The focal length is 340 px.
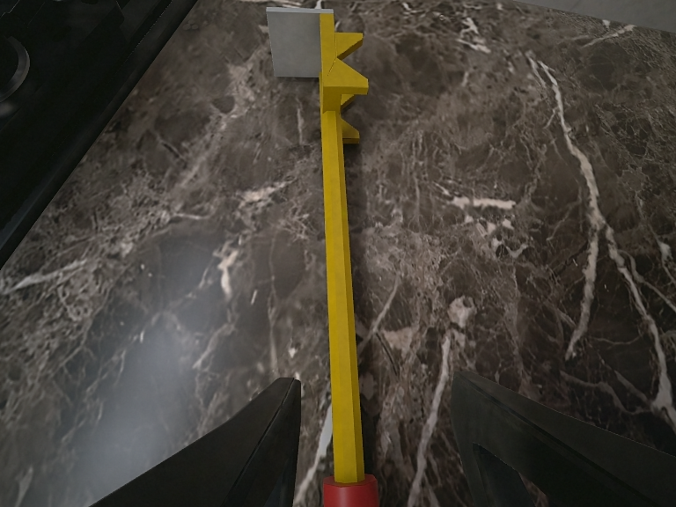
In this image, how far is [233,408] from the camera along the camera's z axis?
5.89 inches

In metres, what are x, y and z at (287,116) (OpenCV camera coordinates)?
(-0.034, -0.091, 0.225)

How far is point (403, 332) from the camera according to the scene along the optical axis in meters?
0.17

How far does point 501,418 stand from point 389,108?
0.710 feet

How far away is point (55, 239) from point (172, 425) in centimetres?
11.9

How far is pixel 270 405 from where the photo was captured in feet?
0.21

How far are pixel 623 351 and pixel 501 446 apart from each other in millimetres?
160

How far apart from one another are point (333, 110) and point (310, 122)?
0.123ft

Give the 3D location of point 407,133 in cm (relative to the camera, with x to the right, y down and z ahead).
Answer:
(4.7, -8.0, 22.4)

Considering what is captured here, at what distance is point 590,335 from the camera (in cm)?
17.3

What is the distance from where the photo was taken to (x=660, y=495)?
0.03 metres

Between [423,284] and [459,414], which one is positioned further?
[423,284]

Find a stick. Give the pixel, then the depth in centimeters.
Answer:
(309, 30), 20.6 centimeters

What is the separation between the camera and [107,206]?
18.9cm

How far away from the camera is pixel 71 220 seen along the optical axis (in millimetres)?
185

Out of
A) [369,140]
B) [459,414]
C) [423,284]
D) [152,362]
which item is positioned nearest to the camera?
[459,414]

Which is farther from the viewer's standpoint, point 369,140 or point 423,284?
point 369,140

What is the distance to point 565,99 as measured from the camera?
0.811 ft
